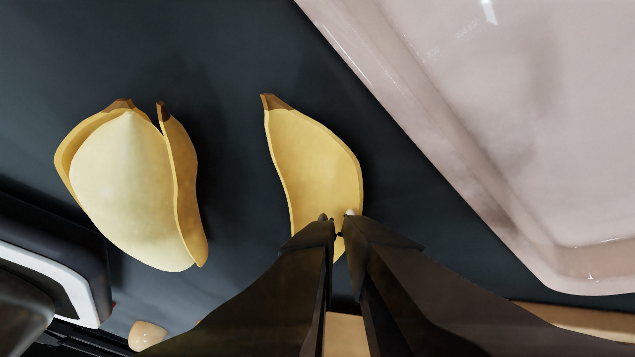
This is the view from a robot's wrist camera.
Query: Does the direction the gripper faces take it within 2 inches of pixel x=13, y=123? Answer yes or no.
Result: No.
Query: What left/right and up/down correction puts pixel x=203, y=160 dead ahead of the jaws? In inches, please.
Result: 2 left / 1 up
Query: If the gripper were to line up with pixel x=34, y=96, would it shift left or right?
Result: left
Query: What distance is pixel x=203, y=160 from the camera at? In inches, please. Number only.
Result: 4
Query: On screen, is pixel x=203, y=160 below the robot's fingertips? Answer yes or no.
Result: No.
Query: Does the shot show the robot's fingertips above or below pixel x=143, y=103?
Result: Below.
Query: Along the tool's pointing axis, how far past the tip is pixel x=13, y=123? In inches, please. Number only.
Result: 1
